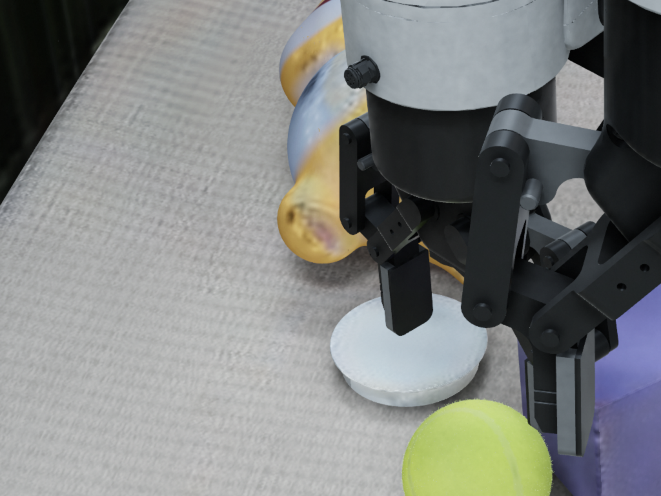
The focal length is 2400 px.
### Which one's nearer, the spot at [394, 326] or the spot at [507, 37]?
The spot at [507, 37]

### What's the z-distance of the spot at [474, 308] from the camera?
629 mm

### Check whether the distance from the camera to the spot at [594, 423] is below 2000 mm. Yes or no?
Yes

### Depth estimate for the spot at [587, 422], please.
659 mm

### Judging from the image, how far is the spot at [474, 308] from the spot at [594, 423]?
422 mm

### depth from camera for the spot at [428, 326]
1178 mm

